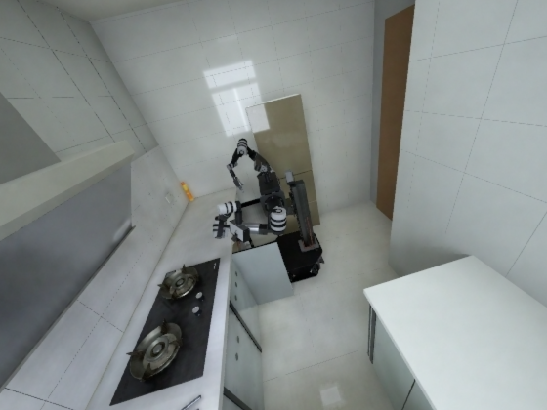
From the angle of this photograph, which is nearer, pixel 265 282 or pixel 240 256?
pixel 240 256

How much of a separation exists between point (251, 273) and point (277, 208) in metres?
0.72

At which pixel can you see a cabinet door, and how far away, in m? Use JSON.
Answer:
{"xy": [265, 279], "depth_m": 1.724}

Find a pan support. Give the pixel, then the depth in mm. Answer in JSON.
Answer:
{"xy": [138, 366], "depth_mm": 944}

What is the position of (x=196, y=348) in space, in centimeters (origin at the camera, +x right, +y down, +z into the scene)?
(-36.9, 70.0, 95.3)

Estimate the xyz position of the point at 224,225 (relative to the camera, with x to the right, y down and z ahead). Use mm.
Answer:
(-327, 143, 1323)

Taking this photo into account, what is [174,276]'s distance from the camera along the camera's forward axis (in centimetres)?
138.9

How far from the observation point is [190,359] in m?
0.92

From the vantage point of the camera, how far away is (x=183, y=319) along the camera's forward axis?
111.1 cm

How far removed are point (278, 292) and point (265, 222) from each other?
0.85 meters

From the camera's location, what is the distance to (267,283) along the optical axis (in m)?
1.75

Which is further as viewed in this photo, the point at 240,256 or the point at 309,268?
the point at 309,268

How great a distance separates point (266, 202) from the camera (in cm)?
147.2

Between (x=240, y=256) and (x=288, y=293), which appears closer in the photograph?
(x=240, y=256)

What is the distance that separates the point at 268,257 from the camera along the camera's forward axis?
1591 mm

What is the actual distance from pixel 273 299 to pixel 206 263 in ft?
2.66

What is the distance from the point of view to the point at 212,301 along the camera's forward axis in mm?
1162

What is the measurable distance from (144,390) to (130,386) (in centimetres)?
8.5

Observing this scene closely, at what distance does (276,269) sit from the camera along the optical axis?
1676mm

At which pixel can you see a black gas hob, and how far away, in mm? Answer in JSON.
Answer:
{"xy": [189, 317], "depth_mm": 1109}
